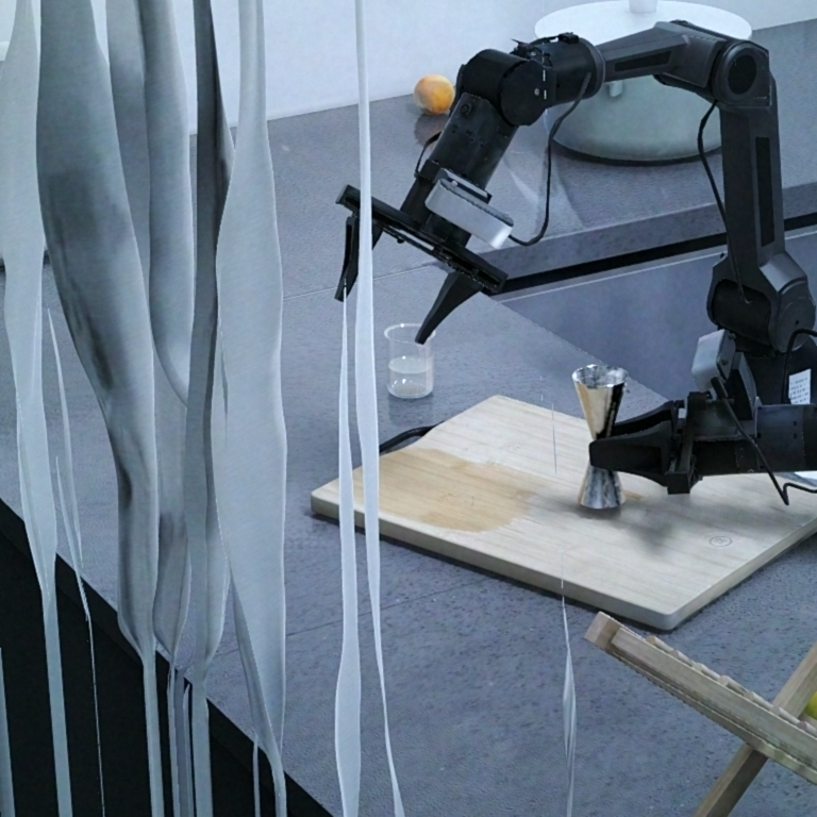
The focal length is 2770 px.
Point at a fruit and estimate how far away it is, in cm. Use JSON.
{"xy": [434, 88], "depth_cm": 344.0}
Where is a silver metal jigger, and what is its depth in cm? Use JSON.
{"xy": [595, 386], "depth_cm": 229.6}
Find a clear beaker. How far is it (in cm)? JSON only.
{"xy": [413, 359], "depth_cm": 261.8}
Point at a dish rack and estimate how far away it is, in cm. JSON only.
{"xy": [778, 731], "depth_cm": 153.4}
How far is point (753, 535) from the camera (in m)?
2.314
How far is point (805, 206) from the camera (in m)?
3.212
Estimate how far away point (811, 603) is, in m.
2.240
